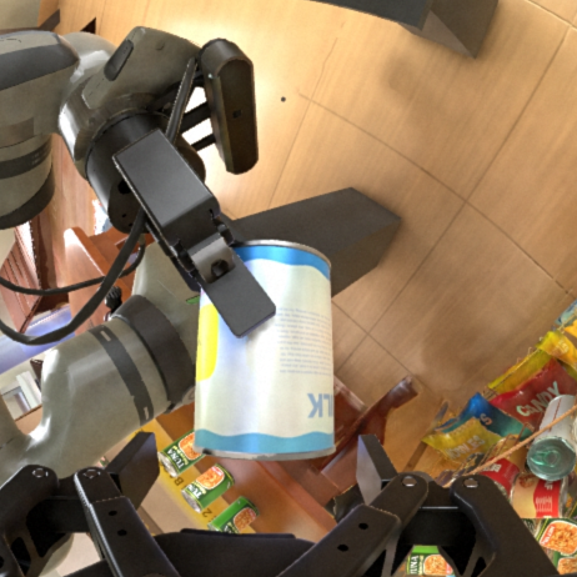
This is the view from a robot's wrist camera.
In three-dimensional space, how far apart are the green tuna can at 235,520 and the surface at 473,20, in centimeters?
91cm.

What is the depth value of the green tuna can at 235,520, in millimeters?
549mm.

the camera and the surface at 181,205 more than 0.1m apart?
Yep.

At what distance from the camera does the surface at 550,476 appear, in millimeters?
259mm.

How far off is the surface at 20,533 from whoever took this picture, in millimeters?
63mm.

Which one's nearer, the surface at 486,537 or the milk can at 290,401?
The surface at 486,537.

